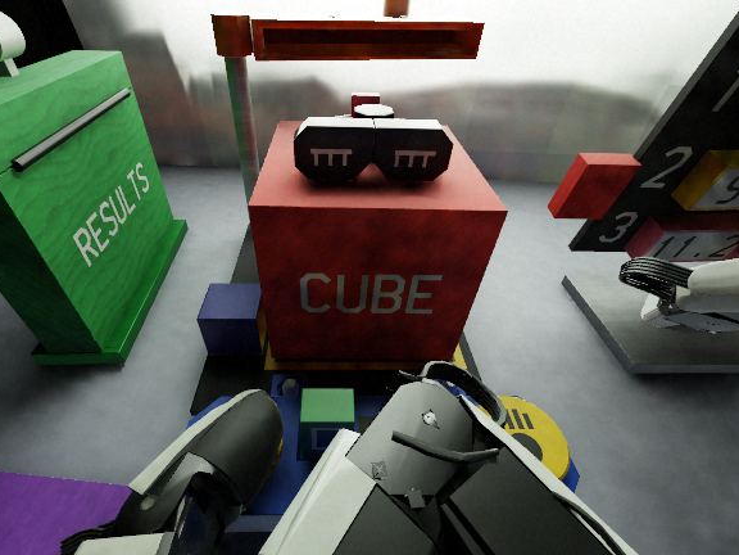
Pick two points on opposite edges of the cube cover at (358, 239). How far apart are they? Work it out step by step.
Actual size ≈ 10.2 cm
Opposite edges: (253, 239), (496, 241)
Size in the image = √((496 - 253)² + (241 - 239)²) = 243 px
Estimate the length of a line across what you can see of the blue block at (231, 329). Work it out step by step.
Actual size ≈ 3.9 cm
Opposite edges: (231, 284), (231, 354)
Size in the image = 354 - 284 = 70 px
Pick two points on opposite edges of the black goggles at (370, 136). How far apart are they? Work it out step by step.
Actual size ≈ 6.3 cm
Opposite edges: (294, 135), (450, 138)
Size in the image = √((450 - 294)² + (138 - 135)²) = 156 px
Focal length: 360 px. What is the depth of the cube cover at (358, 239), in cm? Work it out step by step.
Depth = focal length × actual size / size in the image = 360 × 10.2 / 243 = 15.1 cm
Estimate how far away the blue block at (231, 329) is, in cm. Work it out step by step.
Depth = focal length × actual size / size in the image = 360 × 3.9 / 70 = 20.1 cm
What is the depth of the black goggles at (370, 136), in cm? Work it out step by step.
Depth = focal length × actual size / size in the image = 360 × 6.3 / 156 = 14.5 cm
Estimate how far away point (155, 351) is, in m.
0.208
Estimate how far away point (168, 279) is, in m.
0.256
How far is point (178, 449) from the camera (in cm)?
10.9
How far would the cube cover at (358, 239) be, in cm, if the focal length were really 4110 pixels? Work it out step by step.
Depth = focal length × actual size / size in the image = 4110 × 10.2 / 243 = 172.5 cm
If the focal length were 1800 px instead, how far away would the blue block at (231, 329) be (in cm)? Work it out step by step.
Depth = focal length × actual size / size in the image = 1800 × 3.9 / 70 = 100.3 cm
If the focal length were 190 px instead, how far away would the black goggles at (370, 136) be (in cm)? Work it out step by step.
Depth = focal length × actual size / size in the image = 190 × 6.3 / 156 = 7.7 cm
